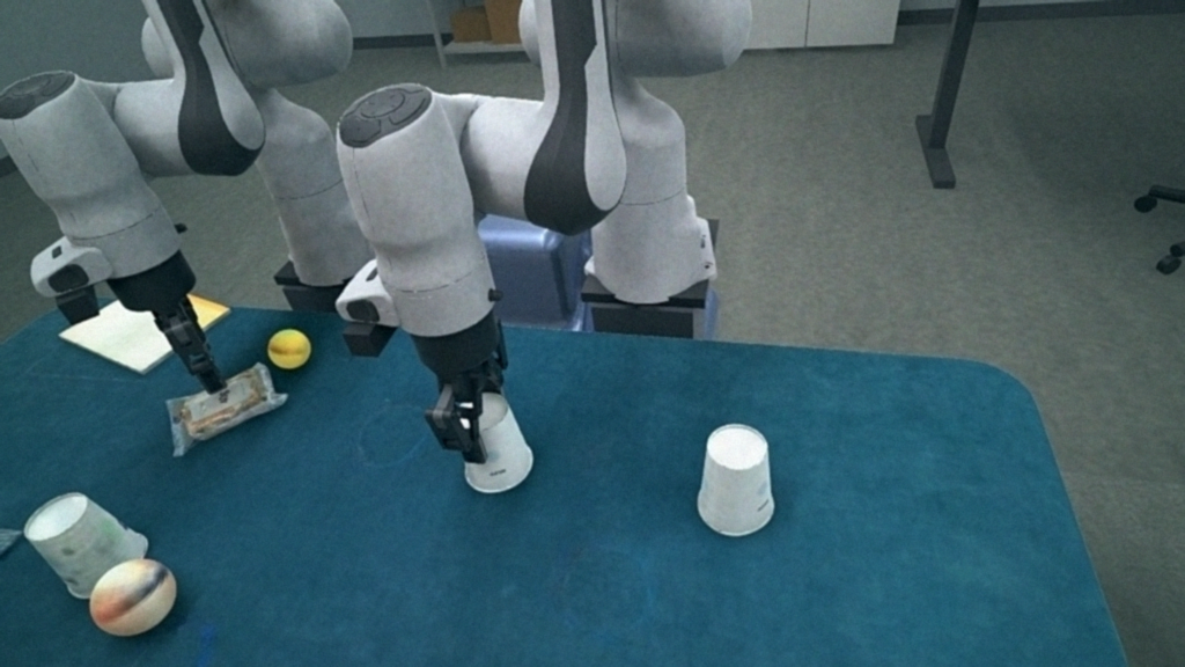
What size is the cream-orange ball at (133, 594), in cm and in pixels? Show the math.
True span ≈ 6.2 cm
Endpoints: (133, 560), (133, 634)
Span in pixels = 634 - 560 = 74 px
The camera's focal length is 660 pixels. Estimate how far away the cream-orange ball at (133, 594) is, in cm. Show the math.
Depth = focal length * true span / span in pixels = 660 * 6.2 / 74 = 55.3 cm
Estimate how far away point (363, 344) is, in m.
0.561
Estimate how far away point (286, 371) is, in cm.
87.5
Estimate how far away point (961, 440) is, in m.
0.668
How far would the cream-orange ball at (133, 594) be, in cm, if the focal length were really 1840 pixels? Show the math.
Depth = focal length * true span / span in pixels = 1840 * 6.2 / 74 = 154.2 cm
